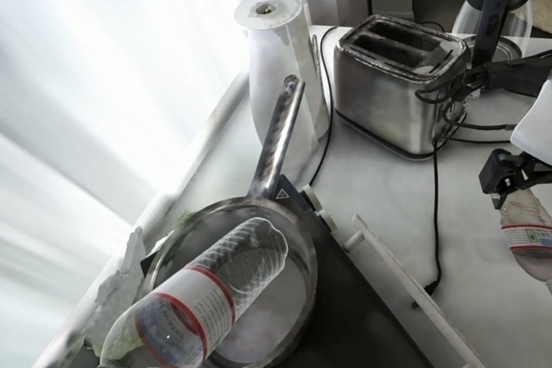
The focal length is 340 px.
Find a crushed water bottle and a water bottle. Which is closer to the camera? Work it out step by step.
Crushed water bottle: pixel (533, 248), depth ≈ 49.5 cm
Water bottle: pixel (191, 314), depth ≈ 23.1 cm
Compare the depths: 23.1 < 49.5
Closer: water bottle
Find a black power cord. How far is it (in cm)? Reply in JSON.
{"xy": [432, 286], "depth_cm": 51.5}
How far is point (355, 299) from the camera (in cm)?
34.0
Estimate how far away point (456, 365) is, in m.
0.465
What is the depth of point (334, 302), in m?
0.342
